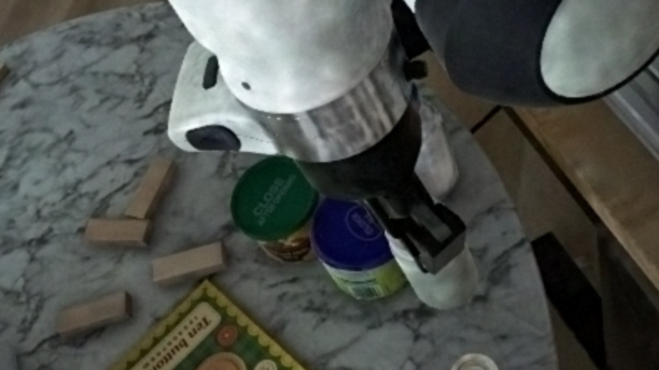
**Question:** Tell me how far into the scene the can located at (392, 283) sits, measured from the camera. Give it in metres. Answer in JSON.
**Answer:** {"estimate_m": 0.715}

**Question:** From the camera, how far is the surface at (273, 190)? Give it in metres. Answer in JSON.
**Answer:** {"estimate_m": 0.746}

**Question:** Estimate the camera's range to the wooden block located at (145, 201). Give it in metres. Answer in JSON.
**Answer:** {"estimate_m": 0.854}

**Question:** The can located at (392, 283) to the wooden block located at (145, 201), how far? Give it in metres. Answer in JSON.
**Answer:** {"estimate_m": 0.297}

